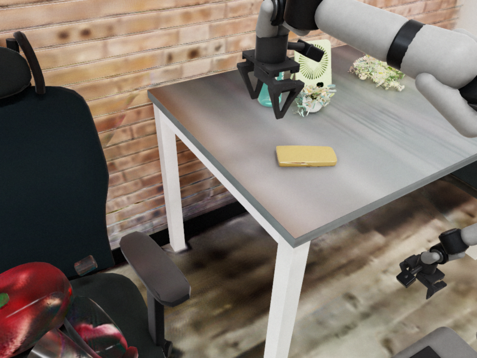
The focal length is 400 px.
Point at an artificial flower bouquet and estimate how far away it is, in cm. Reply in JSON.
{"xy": [381, 70], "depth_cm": 141.9}
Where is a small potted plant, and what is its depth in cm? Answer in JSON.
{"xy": [316, 97], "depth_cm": 126.8}
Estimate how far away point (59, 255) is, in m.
1.104
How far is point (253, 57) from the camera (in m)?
0.736
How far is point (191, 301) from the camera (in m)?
1.603
